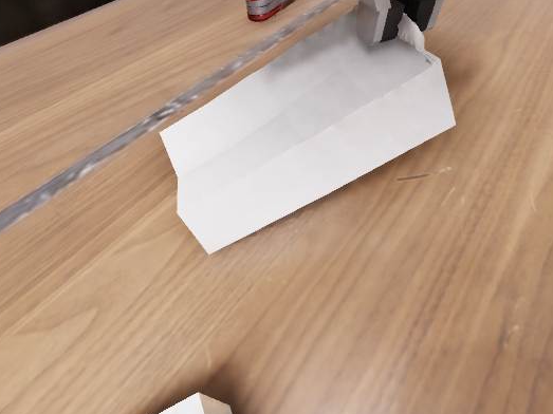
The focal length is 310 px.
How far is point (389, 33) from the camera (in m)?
0.154
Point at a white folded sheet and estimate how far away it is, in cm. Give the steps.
Location: (358, 90)
Edges: (177, 187), (429, 52)
Span in pixels = √((429 - 177)² + (187 - 52)²) = 286 px
Real span ≈ 15.0 cm
Depth = focal length × real span / span in pixels = 310 × 15.0 / 286 = 16.3 cm
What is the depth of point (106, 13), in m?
0.396
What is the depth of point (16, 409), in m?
0.134
